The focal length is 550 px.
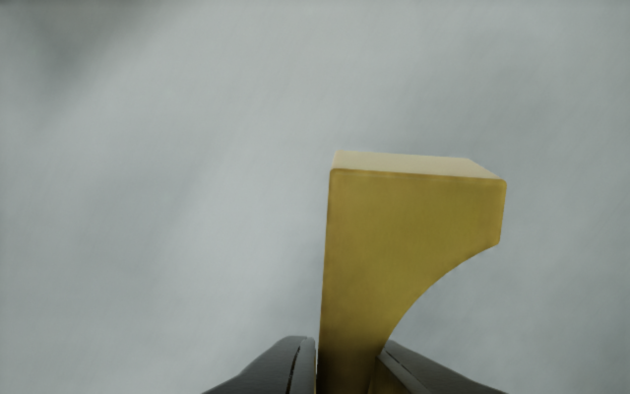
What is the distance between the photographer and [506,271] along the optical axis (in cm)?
21.2

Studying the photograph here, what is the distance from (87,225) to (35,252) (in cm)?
2.3

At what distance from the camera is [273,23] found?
17.7 centimetres

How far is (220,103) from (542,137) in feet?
0.371

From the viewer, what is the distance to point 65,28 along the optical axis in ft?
0.573

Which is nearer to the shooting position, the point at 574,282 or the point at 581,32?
the point at 581,32

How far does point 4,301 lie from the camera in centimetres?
20.8

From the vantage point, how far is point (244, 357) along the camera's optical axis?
22.1cm

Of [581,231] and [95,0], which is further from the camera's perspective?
[581,231]

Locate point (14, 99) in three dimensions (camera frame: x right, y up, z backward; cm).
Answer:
(-10.0, 3.2, -18.2)

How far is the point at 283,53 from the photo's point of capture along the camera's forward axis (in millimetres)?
180

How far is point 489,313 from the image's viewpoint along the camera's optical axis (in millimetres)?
218

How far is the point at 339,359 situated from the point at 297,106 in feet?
0.388

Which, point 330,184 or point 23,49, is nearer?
point 330,184

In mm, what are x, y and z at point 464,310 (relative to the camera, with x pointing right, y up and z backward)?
(59, -45, -217)

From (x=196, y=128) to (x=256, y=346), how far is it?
9.1 cm

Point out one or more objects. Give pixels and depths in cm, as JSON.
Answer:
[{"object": "yellow arch block", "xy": [406, 221], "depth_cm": 7.8}]

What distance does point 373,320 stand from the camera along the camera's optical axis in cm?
8.1
